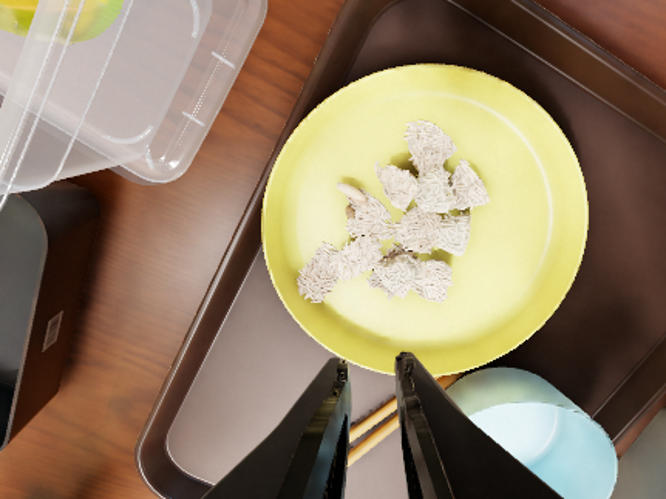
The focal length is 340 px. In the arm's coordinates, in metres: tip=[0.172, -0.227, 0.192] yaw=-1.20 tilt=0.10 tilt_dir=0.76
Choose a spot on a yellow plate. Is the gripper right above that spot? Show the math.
Yellow plate: at (493, 294)
Where the gripper would land: (377, 234)
Offset right in the image: about 0.075 m
Offset up in the image: about -0.044 m
Image right, in the arm's axes = (cos(yaw), sin(yaw)) = (cos(-1.20), sin(-1.20)) = (0.362, -0.932)
Image up, in the arm's axes = (-sin(yaw), cos(yaw)) = (0.932, 0.362)
Move = offset right * image right + offset up * image up = 0.075 * (0.362, -0.932) + (-0.044) * (0.932, 0.362) = (-0.014, -0.086) m
Goal = tip + move = (0.172, -0.227) + (-0.014, -0.086) = (0.158, -0.313) m
Length of the move = sqrt((-0.014)^2 + (-0.086)^2) = 0.087 m
Lined up (within 0.02 m)? 0.087 >= 0.02, so no
